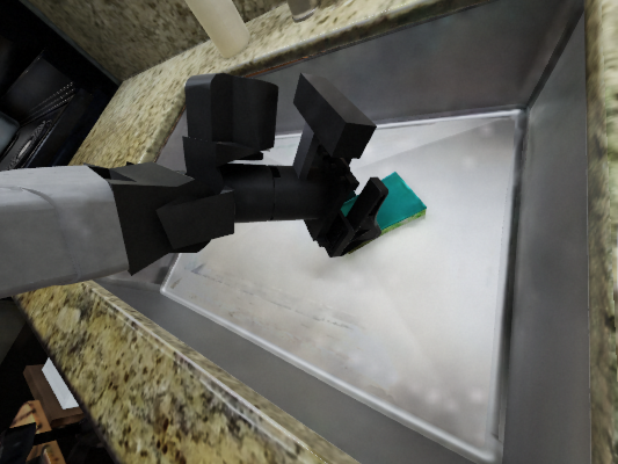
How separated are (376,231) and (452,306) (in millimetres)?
112

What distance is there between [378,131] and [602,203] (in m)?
0.298

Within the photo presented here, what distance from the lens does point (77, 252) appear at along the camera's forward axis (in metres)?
0.105

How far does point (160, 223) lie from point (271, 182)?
0.099 meters

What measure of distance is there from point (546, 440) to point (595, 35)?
261mm

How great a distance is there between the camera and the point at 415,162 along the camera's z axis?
0.349 metres

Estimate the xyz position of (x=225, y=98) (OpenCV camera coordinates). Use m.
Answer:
(-0.060, -0.095, 0.155)

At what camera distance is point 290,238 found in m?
0.382

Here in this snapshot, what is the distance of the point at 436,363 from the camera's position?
0.251 m

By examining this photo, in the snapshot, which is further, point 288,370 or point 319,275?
point 319,275

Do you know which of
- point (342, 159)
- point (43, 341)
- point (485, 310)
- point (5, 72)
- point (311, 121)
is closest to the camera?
point (311, 121)

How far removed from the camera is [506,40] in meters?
0.261

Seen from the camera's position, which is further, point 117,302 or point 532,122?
point 532,122

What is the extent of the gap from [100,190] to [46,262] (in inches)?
1.71

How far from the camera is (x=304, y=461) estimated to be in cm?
13.1

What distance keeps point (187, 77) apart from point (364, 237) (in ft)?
1.515

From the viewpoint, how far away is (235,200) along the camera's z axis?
189 mm

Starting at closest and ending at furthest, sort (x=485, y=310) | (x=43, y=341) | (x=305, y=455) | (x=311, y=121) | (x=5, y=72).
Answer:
(x=305, y=455)
(x=311, y=121)
(x=485, y=310)
(x=43, y=341)
(x=5, y=72)

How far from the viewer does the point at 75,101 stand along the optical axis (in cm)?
54.7

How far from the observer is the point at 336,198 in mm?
219

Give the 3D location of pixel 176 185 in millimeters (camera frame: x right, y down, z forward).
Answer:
(-85, -30, 136)

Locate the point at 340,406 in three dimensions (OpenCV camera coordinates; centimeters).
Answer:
(2.7, 16.6, 22.4)

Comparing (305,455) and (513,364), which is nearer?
(305,455)
